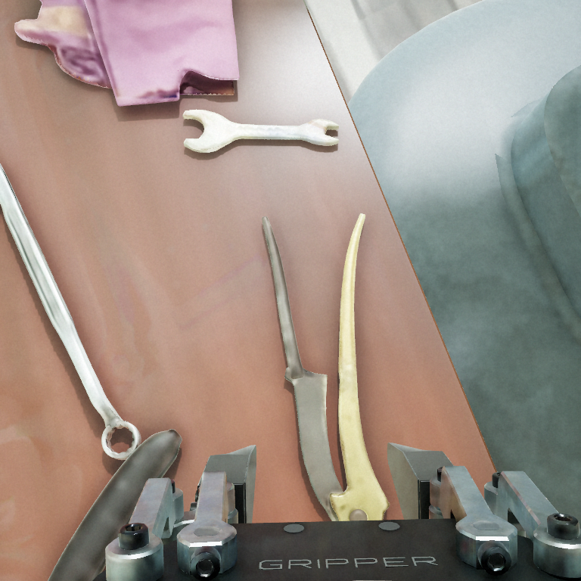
Q1. What depth does the camera see the open end wrench at pixel column 222, row 128 at, in cm? Round it. Spell it out.
A1. thirty-four centimetres

Q2. What depth does the camera see the long silver wrench at pixel column 63, row 315 at, in cm? Round it. Spell it out.
A2. thirty centimetres

Q3. What depth does the camera see pixel column 452, row 501 at, in cm? Round it. Spell it out.
A3. fourteen centimetres

Q4. What depth does the camera see pixel column 497, row 558 at, in cm? Round it. Spell it out.
A4. eleven centimetres

Q5. What depth does the camera see pixel column 539, row 117 at, in cm? Round it. Spell it out.
A5. fifty centimetres

Q6. What depth does the camera see pixel column 541, row 542 at, in cm? Round it. Spell it out.
A6. eleven centimetres

